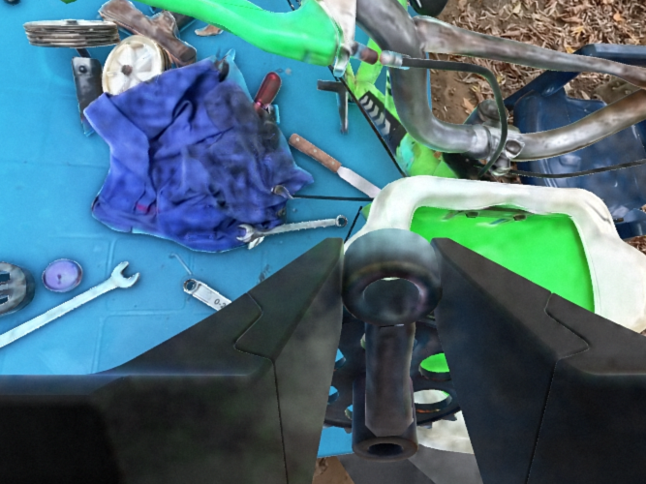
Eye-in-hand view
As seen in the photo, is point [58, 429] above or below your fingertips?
below
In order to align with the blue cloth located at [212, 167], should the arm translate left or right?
left
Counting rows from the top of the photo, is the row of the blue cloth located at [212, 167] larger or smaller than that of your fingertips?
smaller
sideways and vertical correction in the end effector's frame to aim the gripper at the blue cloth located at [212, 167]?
19.2 centimetres left and 8.2 centimetres down
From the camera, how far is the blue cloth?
47.9 centimetres
